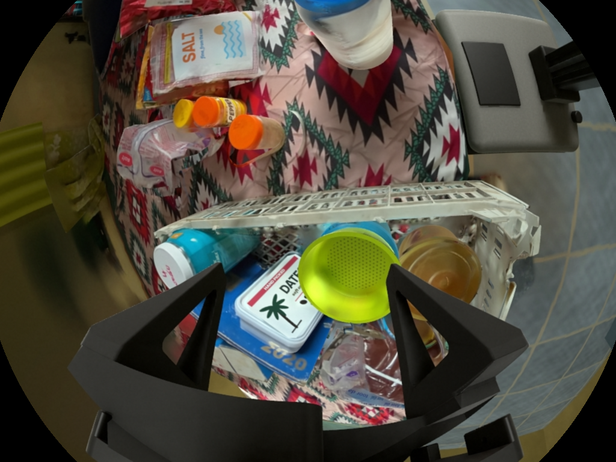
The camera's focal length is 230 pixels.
**Question:** Relative distance to fingertips: is the lime green bowl at (x=354, y=296) or the white salt packet at (x=194, y=56) closer?
**Answer:** lime green bowl

**Question:** Left or right: which way must the jaws travel to line up with pixel (x=224, y=78)?
**Answer:** left

**Question:** how far is pixel (x=290, y=299) away from the gripper tips
Report lengths in centimetres. Digits only.
**Answer:** 21.1

**Question:** How far is pixel (x=348, y=37) from my fingertips in centimetres? Digits only.
**Answer:** 21.1

**Question:** Approach-axis distance from fingertips to pixel (x=224, y=78), please. Report lengths in centimetres. Digits only.
**Answer:** 28.8

